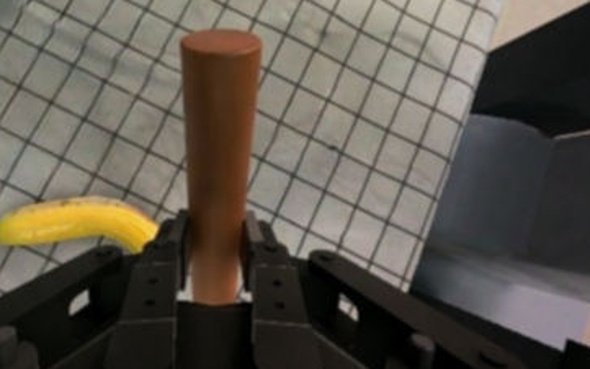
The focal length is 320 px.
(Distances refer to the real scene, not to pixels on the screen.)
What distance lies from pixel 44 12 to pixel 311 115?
314 millimetres

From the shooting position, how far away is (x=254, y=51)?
9.1 centimetres

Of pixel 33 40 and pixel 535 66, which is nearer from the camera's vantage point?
pixel 33 40

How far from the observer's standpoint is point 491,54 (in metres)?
0.744

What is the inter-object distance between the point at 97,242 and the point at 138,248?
5.2cm

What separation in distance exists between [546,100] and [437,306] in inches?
14.81

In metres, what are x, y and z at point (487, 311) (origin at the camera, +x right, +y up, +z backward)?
(0.380, -0.267, -0.837)

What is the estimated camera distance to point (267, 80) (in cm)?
35.6

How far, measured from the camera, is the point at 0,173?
0.261 meters

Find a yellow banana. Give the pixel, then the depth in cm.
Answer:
(51,216), 25.4 cm

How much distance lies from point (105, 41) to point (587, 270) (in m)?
0.645

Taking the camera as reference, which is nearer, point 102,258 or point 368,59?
point 102,258

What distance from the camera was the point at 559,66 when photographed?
59.3cm

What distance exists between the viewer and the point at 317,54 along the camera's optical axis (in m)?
0.375

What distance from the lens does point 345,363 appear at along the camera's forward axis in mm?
74

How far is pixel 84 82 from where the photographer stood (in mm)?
291

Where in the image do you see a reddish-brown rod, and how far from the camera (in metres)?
(208, 149), 0.105 metres

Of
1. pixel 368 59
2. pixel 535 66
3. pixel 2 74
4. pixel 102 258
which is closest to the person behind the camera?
pixel 102 258

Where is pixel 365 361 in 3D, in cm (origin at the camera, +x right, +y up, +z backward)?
(1.6, -4.9, -10.1)
